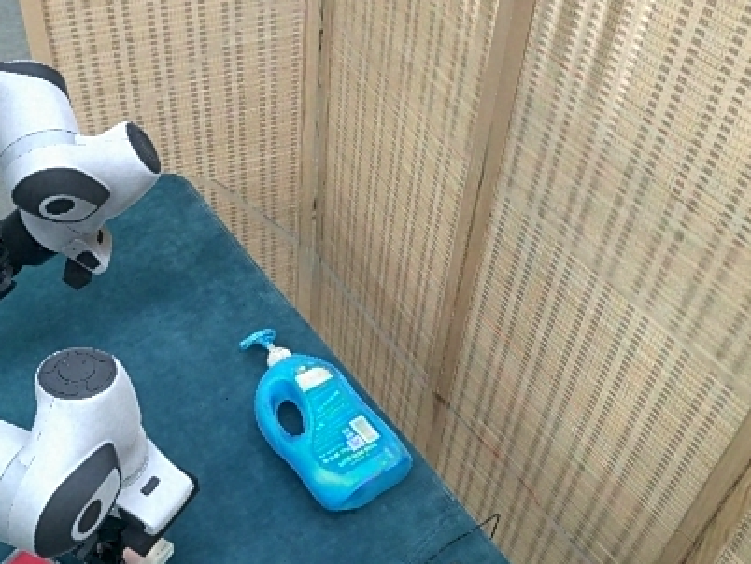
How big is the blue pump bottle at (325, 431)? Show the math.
Physical size ≈ 22.0 cm
Edges: (271, 367), (379, 494)
Size in the image = √((379 − 271)² + (494 − 367)²) = 167 px
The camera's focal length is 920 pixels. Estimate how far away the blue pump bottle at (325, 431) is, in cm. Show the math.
Depth = focal length × physical size / size in the image = 920 × 22.0 / 167 = 121.2 cm
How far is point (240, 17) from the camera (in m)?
1.56
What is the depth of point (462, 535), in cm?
112.6
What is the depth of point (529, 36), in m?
1.10
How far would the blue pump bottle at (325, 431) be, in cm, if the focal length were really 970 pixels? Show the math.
Depth = focal length × physical size / size in the image = 970 × 22.0 / 167 = 127.8 cm
